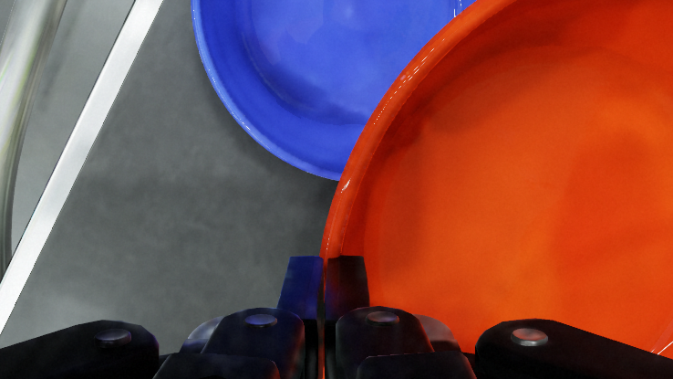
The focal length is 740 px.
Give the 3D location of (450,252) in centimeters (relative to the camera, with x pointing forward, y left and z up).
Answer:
(18.9, -2.9, -1.6)

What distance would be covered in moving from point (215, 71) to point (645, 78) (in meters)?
0.150

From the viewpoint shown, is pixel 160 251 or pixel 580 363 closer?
pixel 580 363

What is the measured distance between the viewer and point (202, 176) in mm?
325

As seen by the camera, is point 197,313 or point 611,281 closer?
point 611,281

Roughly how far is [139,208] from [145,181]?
0.012 metres

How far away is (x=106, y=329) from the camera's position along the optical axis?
0.095m

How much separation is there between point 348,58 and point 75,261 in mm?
148

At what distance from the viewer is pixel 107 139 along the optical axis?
1.027 feet

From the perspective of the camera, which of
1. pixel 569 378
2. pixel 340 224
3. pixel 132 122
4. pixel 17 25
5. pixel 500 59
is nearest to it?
pixel 569 378

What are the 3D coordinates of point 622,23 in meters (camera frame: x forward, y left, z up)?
(0.177, -0.068, 0.040)

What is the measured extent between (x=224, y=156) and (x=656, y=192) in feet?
0.609

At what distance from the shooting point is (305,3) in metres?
0.318

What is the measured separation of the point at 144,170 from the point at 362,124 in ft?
0.320

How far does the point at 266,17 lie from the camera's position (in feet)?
1.039

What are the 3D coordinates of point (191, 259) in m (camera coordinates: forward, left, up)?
(0.331, 0.065, -0.031)

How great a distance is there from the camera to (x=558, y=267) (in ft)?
0.641

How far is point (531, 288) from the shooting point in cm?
19.5

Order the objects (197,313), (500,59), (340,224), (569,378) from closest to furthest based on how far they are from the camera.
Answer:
(569,378), (340,224), (500,59), (197,313)

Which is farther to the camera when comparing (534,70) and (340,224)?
(534,70)

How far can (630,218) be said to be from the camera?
7.83 inches

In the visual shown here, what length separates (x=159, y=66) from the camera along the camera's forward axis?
0.313 m

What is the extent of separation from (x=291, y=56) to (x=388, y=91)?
0.193 meters
